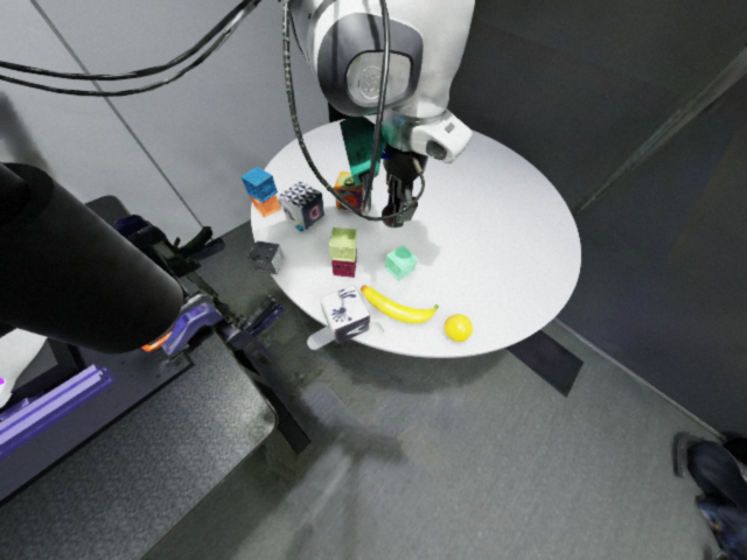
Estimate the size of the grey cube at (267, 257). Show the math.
Real span ≈ 7.8 cm
Edges: (249, 254), (283, 260)
Apparent span = √((283 − 249)² + (260 − 254)²) = 35 px
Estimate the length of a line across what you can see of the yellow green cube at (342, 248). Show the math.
Real span ≈ 7.3 cm
Edges: (341, 261), (344, 228)
Apparent span = √((344 − 341)² + (261 − 228)²) = 33 px
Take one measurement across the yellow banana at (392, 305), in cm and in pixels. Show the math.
Real span ≈ 15.3 cm
Edges: (365, 298), (431, 317)
Apparent span = √((431 − 365)² + (317 − 298)²) = 69 px
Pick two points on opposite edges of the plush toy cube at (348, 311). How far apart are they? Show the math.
Real span ≈ 10.1 cm
Edges: (340, 290), (358, 334)
Apparent span = √((358 − 340)² + (334 − 290)²) = 48 px
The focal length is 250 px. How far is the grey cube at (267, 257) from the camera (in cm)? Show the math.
Depth = focal length × real span / apparent span = 250 × 7.8 / 35 = 55.7 cm
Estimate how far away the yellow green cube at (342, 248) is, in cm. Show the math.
Depth = focal length × real span / apparent span = 250 × 7.3 / 33 = 55.3 cm
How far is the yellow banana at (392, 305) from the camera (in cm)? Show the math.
Depth = focal length × real span / apparent span = 250 × 15.3 / 69 = 55.4 cm
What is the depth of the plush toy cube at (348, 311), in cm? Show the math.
Depth = focal length × real span / apparent span = 250 × 10.1 / 48 = 52.6 cm
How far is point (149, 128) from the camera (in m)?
0.996
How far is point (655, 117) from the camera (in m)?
0.744
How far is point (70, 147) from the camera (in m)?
0.876
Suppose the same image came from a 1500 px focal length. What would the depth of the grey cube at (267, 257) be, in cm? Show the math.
Depth = focal length × real span / apparent span = 1500 × 7.8 / 35 = 334.3 cm
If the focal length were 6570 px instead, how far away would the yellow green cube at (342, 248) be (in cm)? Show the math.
Depth = focal length × real span / apparent span = 6570 × 7.3 / 33 = 1453.4 cm
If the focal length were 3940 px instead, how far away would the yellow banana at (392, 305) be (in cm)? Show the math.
Depth = focal length × real span / apparent span = 3940 × 15.3 / 69 = 873.7 cm
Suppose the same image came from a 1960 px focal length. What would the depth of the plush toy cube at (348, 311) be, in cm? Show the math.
Depth = focal length × real span / apparent span = 1960 × 10.1 / 48 = 412.4 cm
